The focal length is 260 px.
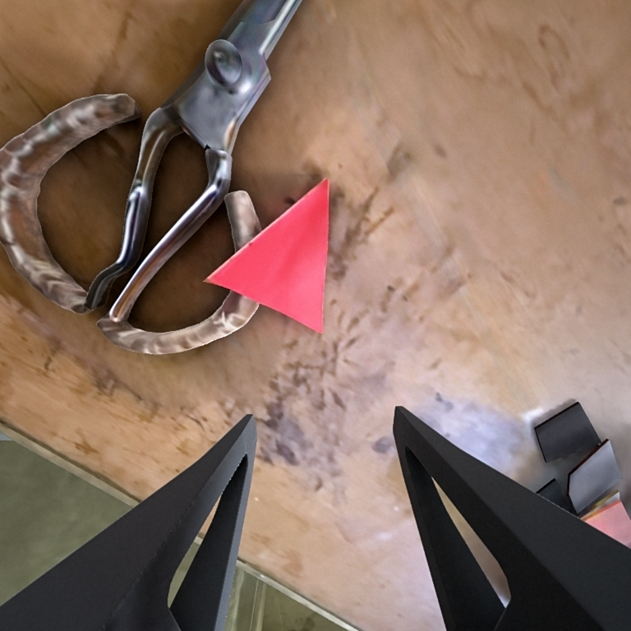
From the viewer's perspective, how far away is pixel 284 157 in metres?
0.125

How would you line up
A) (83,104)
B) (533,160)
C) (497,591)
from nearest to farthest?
(83,104) → (533,160) → (497,591)

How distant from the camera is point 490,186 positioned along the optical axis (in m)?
0.130

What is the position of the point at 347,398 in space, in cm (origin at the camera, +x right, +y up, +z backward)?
(2.1, -5.4, -16.6)

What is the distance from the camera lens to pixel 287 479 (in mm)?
185

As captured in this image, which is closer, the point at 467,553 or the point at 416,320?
the point at 467,553

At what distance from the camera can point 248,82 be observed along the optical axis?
0.109 meters

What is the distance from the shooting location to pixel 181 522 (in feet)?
0.177

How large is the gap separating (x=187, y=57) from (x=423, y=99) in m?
0.107

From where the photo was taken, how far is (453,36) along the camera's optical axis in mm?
112

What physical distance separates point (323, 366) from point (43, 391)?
6.91 inches

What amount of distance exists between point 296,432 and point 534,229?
7.26 inches

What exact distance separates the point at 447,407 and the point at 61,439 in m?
0.259

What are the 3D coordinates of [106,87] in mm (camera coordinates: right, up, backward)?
(-94, 103, -115)

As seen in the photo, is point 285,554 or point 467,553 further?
point 285,554

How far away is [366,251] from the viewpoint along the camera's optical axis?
139 mm

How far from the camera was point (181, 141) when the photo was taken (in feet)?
0.400
